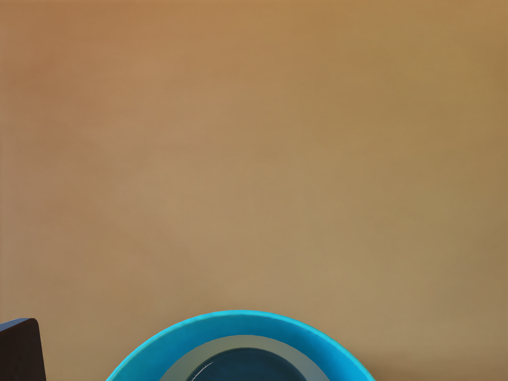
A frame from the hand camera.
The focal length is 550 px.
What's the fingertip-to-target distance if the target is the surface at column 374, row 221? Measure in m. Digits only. 0.141
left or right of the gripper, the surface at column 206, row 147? left
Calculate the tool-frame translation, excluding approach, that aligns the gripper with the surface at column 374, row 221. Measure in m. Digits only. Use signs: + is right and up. [0.040, -0.030]
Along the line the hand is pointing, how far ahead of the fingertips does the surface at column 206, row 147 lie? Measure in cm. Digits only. 14.9
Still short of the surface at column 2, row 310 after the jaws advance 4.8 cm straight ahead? Yes.
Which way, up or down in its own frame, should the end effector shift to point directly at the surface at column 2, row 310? down
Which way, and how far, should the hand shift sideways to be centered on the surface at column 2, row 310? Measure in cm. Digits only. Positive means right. -10.8
